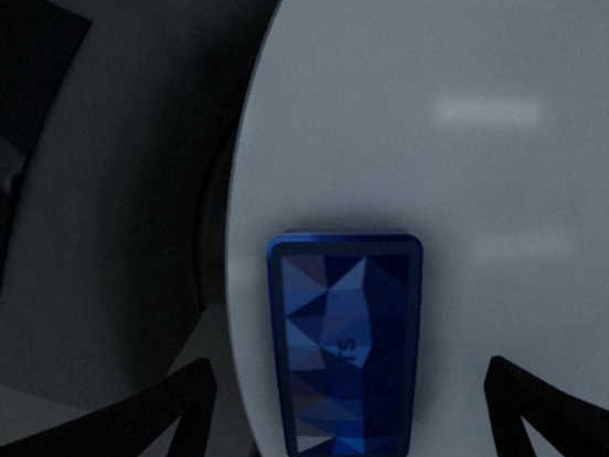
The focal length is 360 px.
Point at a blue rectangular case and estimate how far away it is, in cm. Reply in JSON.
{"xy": [365, 358], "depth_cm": 11.2}
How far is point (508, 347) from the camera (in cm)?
13.4
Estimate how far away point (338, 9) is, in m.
0.11
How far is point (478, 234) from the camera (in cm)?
12.6
